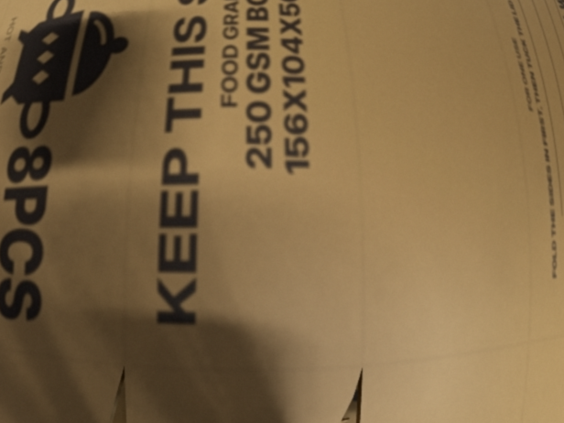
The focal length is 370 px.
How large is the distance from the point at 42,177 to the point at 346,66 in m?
0.082

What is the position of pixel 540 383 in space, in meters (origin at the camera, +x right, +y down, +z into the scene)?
(0.076, 0.046, 0.079)

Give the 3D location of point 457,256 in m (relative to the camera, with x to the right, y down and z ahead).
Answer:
(0.043, 0.010, 0.083)

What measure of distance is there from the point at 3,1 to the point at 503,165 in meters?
0.167

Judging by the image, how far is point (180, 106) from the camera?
84 millimetres

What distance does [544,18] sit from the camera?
0.097 meters

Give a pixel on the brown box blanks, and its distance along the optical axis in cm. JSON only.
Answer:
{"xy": [192, 109], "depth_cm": 8.4}

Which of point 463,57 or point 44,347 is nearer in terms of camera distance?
point 44,347

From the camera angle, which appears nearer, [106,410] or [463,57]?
[106,410]

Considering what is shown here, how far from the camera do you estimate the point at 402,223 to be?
0.272 ft

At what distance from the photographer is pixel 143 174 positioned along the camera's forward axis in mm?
80

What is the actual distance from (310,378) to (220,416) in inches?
0.85

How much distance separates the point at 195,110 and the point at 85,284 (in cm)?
4.8

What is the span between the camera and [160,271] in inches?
2.99

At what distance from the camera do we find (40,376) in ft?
0.222

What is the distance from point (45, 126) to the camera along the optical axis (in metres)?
0.080

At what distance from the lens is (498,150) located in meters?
0.089
